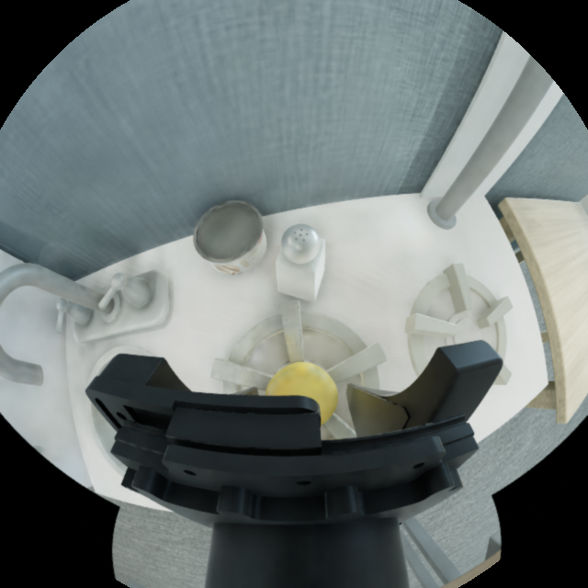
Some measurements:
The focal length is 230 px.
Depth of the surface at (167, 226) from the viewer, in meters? That's 0.207 m.
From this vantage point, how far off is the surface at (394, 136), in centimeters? Looks like 15.1 cm.
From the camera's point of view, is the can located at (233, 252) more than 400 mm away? No
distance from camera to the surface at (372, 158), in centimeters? Roughly 17.6 cm from the viewpoint.
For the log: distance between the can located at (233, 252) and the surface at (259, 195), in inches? Best guess: 2.5 in.
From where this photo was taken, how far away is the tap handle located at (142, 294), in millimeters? Roughly 186 mm from the viewpoint.
